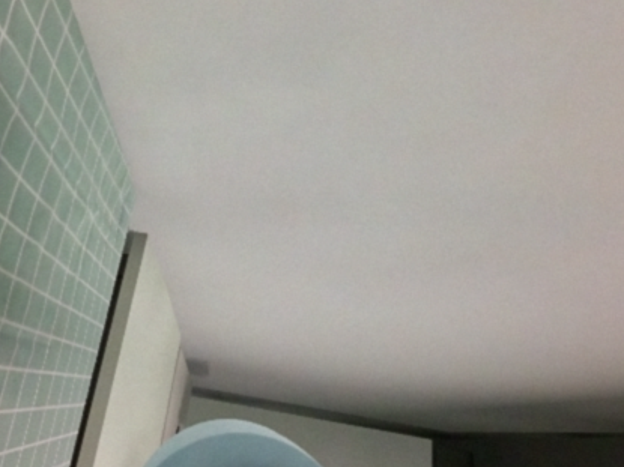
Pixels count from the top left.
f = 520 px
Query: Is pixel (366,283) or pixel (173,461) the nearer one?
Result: pixel (173,461)
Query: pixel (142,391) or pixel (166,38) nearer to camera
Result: pixel (166,38)
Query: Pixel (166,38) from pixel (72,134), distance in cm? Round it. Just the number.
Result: 14
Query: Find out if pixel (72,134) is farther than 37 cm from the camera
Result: Yes
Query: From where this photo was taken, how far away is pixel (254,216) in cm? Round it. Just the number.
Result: 90
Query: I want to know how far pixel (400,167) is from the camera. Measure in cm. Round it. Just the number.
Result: 71
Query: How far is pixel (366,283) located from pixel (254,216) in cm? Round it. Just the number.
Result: 38
